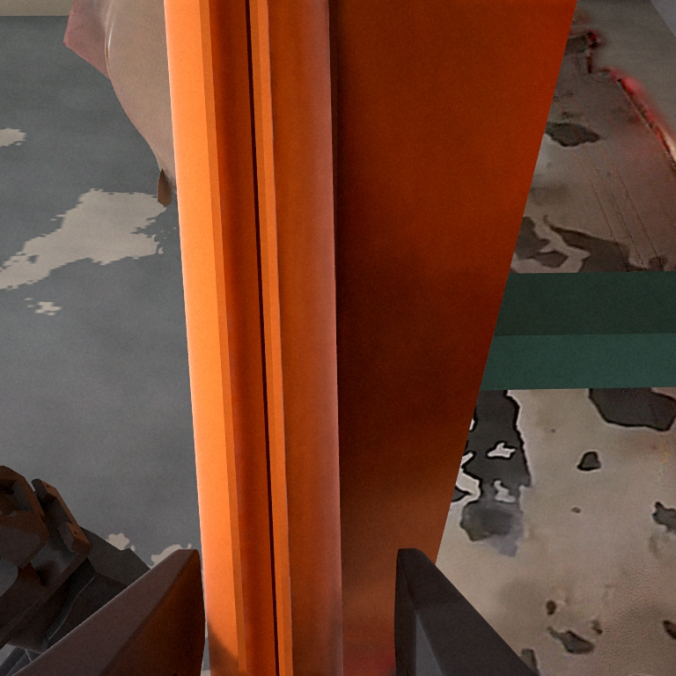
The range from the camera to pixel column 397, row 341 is 0.098 m.
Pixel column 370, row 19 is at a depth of 0.065 m.
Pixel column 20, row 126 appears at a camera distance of 1.469 m.
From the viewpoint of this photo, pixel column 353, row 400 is 0.108 m away.
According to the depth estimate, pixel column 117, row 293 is 1.149 m from the camera.
